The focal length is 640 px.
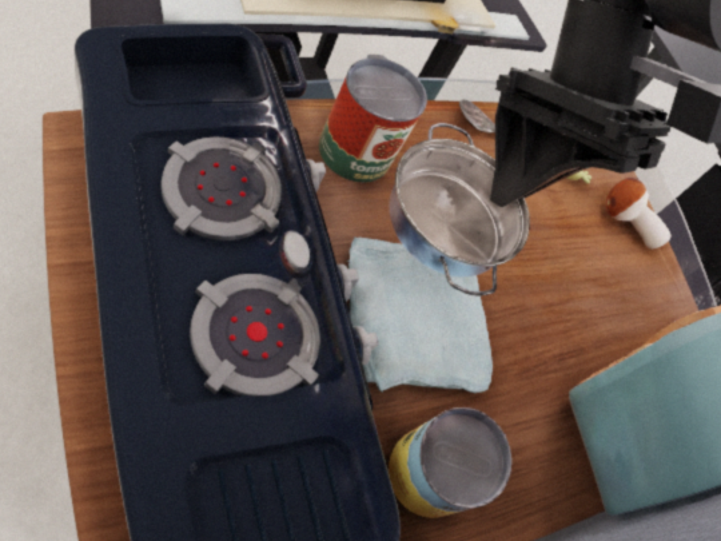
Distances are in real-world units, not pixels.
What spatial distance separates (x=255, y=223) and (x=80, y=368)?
151 millimetres

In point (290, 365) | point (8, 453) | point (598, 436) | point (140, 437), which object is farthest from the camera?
point (8, 453)

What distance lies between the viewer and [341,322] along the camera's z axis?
1.349 ft

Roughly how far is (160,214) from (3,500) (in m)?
0.768

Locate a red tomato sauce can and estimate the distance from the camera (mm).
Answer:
(367, 103), 468 mm

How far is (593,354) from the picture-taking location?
52.8cm

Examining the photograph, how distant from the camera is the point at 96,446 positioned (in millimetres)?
365

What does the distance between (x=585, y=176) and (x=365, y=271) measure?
0.914 feet

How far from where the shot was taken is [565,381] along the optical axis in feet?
1.657

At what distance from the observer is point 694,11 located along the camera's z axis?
27.0cm

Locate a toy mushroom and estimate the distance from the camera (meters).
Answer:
(630, 201), 0.582 meters

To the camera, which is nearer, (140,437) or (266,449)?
(140,437)

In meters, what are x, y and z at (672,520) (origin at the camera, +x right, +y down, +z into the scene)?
(0.187, 0.146, 0.328)

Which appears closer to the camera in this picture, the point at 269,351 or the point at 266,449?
the point at 266,449

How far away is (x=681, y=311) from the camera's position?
592 mm

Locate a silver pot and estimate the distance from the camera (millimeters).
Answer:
(455,238), 440 millimeters

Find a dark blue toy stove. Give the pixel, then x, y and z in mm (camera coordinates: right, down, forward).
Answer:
[214,132], at (-106, -101, 452)

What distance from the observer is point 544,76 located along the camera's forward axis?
377mm

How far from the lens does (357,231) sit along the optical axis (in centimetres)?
50.4

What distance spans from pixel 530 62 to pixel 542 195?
4.691ft

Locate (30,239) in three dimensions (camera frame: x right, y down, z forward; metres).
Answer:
(-0.625, -0.058, 1.096)
